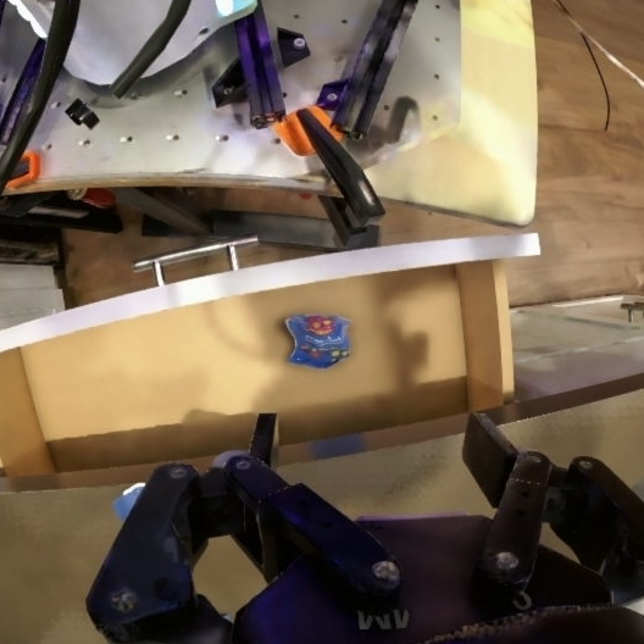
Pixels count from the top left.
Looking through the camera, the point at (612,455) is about 0.29 m away.
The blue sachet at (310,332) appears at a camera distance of 0.40 m.
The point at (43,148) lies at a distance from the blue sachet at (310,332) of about 0.31 m.
